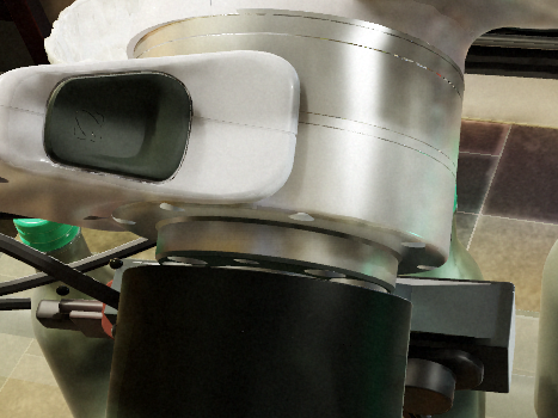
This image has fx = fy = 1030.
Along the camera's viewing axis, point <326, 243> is 24 centimetres out.
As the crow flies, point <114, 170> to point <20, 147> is 2 centimetres.
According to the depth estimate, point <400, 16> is 24 centimetres from the camera.
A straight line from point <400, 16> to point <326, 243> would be 5 centimetres long.
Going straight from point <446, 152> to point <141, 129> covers 8 centimetres.
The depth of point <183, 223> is 25 centimetres.
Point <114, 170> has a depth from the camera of 22 centimetres.
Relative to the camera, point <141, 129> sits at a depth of 22 centimetres.
